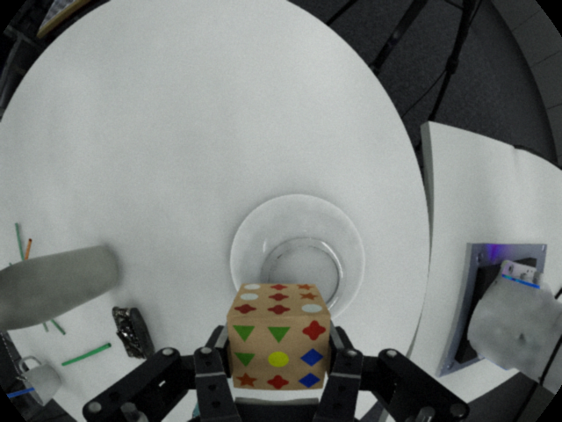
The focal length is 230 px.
The scene depth at the grey bottle seen at column 64, row 279 is 6.1 in.
The sideways and vertical offset from the gripper's axis to the grey bottle seen at column 64, row 279 is 9.0 in to the left and 0.3 in up.
